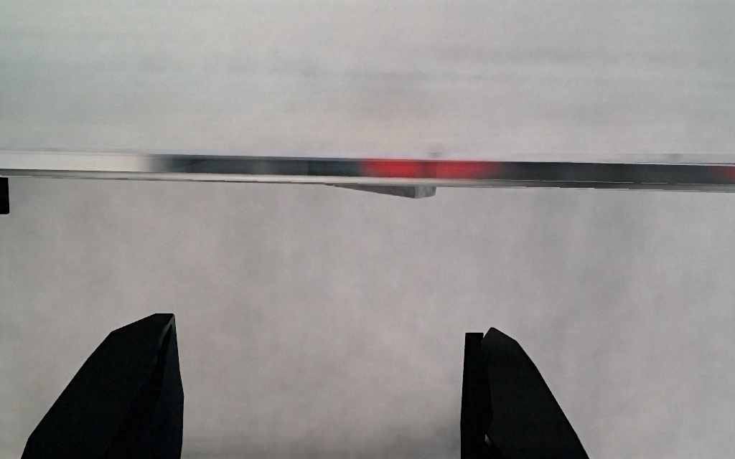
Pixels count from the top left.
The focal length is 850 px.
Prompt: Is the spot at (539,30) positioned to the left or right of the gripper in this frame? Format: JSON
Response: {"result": "right"}

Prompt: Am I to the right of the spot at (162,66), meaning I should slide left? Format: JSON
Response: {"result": true}

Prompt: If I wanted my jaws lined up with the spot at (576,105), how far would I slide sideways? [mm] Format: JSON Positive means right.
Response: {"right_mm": 52}

